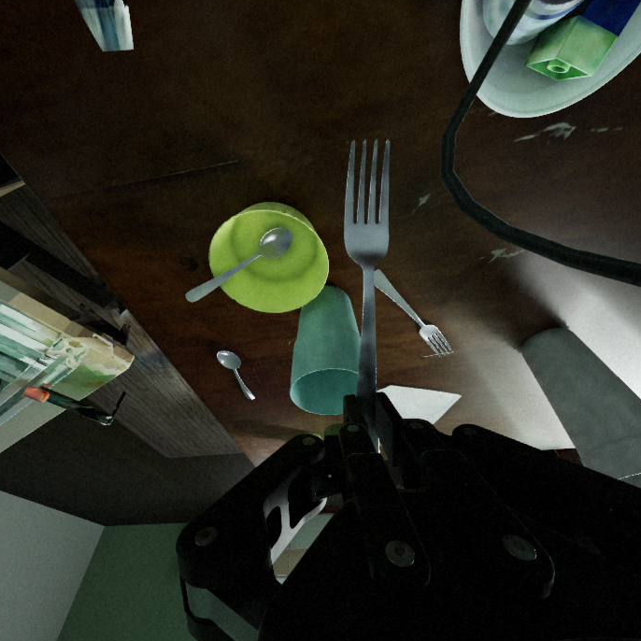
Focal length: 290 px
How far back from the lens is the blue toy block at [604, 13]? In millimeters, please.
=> Approx. 187 mm.
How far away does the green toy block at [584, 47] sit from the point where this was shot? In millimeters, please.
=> Approx. 194 mm.
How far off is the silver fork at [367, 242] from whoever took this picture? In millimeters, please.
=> Approx. 163 mm.
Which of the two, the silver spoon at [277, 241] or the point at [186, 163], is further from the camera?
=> The silver spoon at [277, 241].
